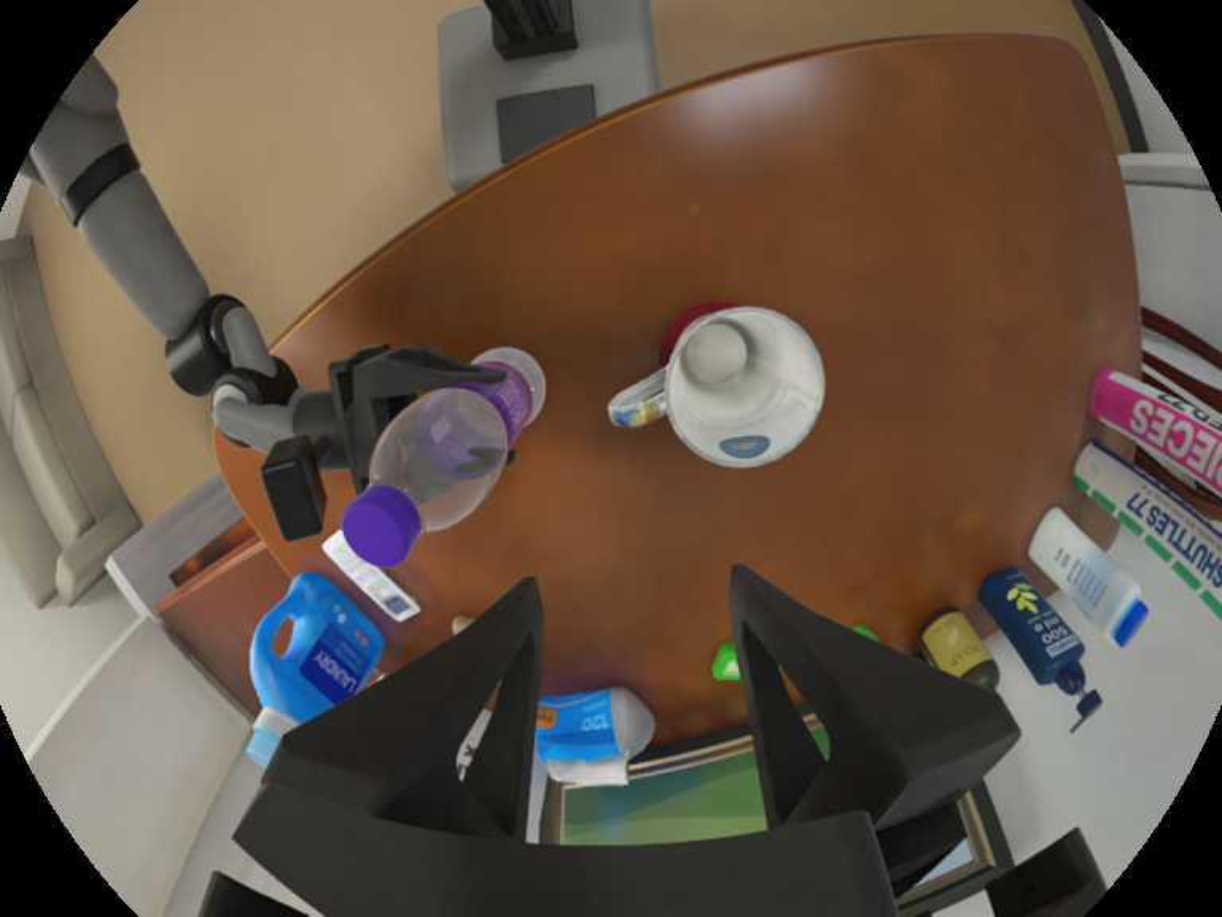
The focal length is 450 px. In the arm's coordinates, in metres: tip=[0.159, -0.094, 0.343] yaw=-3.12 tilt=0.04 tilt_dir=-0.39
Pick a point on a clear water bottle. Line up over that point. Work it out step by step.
Clear water bottle: at (435, 432)
Where the gripper would land: (634, 362)
Error right in the image ~ -0.086 m
Error up in the image ~ 0.016 m (measured parallel to the ground, though from here the point appears below the landing spot)
Image right, in the arm's axes = (cos(yaw), sin(yaw)) = (cos(-3.12), sin(-3.12)) = (-1.000, -0.022)
Image up, in the arm's axes = (-sin(yaw), cos(yaw)) = (0.022, -1.000)
Move = error right * image right + error up * image up = -0.086 * (-1.000, -0.022) + 0.016 * (0.022, -1.000) = (0.086, -0.014) m
New position = tip + move = (0.159, -0.094) + (0.086, -0.014) = (0.245, -0.108) m
Distance to move = sqrt(0.086**2 + (-0.014)**2) = 0.087 m
Already lined up (within 0.02 m)? 0.087 >= 0.02, so no
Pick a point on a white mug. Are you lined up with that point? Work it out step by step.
White mug: at (750, 368)
Where the gripper would land: (634, 362)
Error right in the image ~ 0.089 m
Error up in the image ~ -0.005 m
Image right, in the arm's axes = (cos(yaw), sin(yaw)) = (cos(-3.12), sin(-3.12)) = (-1.000, -0.022)
Image up, in the arm's axes = (-sin(yaw), cos(yaw)) = (0.022, -1.000)
Move = error right * image right + error up * image up = 0.089 * (-1.000, -0.022) + (-0.005) * (0.022, -1.000) = (-0.089, 0.003) m
New position = tip + move = (0.159, -0.094) + (-0.089, 0.003) = (0.070, -0.091) m
Distance to move = sqrt((-0.089)**2 + 0.003**2) = 0.089 m
Lined up (within 0.02 m)? 0.089 >= 0.02, so no
